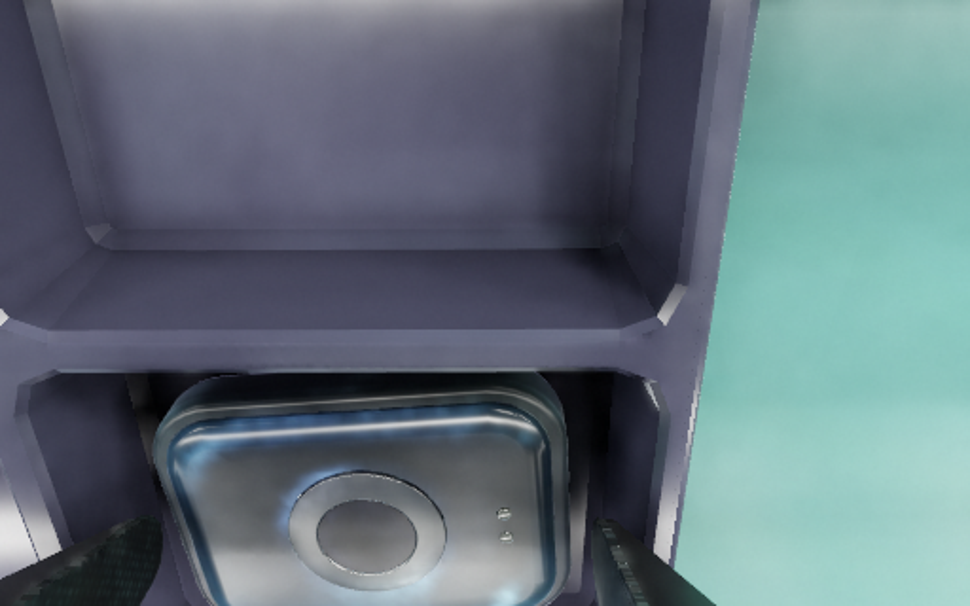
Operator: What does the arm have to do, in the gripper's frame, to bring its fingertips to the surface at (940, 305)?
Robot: I'd say 0.088 meters right, 0.022 meters up and 0.033 meters forward.
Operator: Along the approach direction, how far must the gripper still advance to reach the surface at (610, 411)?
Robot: 0.007 meters forward.
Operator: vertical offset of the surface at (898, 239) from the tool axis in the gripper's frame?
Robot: For the arm to point straight at the surface at (898, 239), its up/down shift in the gripper's frame is 0.033 meters up.
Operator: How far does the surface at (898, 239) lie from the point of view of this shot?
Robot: 0.113 meters from the camera.
